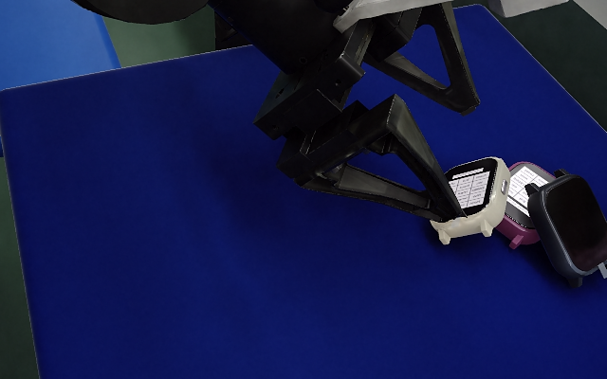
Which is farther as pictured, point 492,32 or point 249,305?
point 492,32

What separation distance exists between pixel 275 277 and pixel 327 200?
6.0 centimetres

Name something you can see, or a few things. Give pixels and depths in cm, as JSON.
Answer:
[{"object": "watch", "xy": [576, 249], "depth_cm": 33.4}]

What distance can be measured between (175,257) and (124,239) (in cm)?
3.0

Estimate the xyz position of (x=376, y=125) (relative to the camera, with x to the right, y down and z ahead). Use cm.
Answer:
(2.9, -2.6, 26.2)

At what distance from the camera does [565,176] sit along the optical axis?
0.35m

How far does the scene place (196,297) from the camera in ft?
1.05

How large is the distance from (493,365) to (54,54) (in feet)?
2.02

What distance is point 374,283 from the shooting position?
33.5 centimetres

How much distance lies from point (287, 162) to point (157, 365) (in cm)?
11.0

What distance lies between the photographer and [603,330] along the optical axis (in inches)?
12.91

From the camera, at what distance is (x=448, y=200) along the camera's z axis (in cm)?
30.1

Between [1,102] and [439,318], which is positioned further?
[1,102]

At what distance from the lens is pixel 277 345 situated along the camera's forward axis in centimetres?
30.8

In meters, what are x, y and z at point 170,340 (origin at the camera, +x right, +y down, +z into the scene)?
(-0.063, 0.071, 0.305)

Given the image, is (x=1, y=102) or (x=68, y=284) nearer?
(x=68, y=284)

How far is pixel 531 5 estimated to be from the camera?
9.81 inches

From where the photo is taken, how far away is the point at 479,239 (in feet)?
1.18
